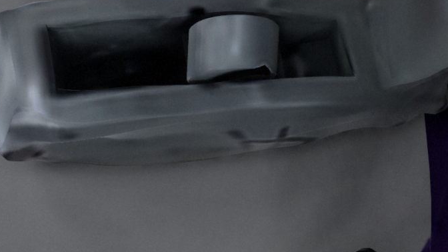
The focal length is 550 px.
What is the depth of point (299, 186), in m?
0.315
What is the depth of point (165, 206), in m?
0.307
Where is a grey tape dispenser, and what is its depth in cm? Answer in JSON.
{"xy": [129, 110], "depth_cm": 22.8}
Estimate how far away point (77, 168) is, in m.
0.304
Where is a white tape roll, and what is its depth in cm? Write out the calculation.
Pixel: (226, 53)
Edge pixels: (233, 14), (233, 80)
Size in pixels = 80 - 14 = 66 px
True size ≈ 2.8 cm
Distance = focal length * true size / size in pixels = 550 * 2.8 / 66 = 23.3 cm
